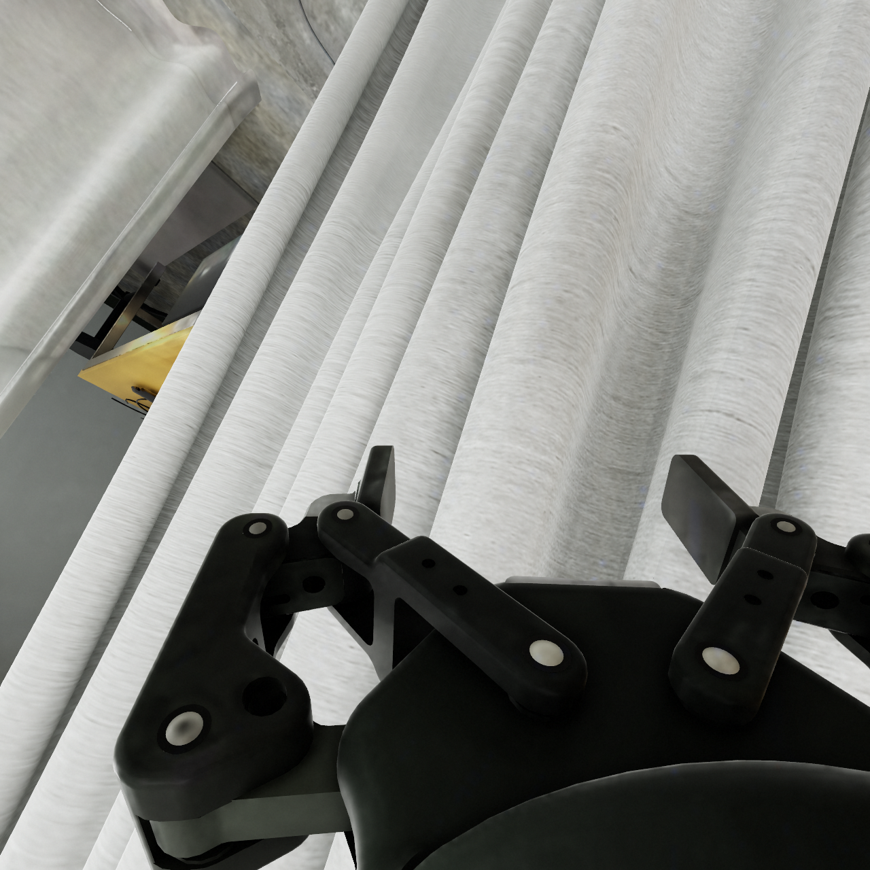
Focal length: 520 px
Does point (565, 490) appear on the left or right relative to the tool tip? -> From what I can see, right.
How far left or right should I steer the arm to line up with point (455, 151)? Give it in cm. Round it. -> About 2 cm to the left, I think.
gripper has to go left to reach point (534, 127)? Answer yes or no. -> no
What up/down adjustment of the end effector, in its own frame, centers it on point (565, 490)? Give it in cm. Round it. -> Move 7 cm down.
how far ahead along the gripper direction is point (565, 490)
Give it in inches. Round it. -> That'd be 4 in.
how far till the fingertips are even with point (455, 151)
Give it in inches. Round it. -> About 14 in, forward only.
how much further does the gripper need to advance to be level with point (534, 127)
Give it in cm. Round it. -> Estimated 29 cm.
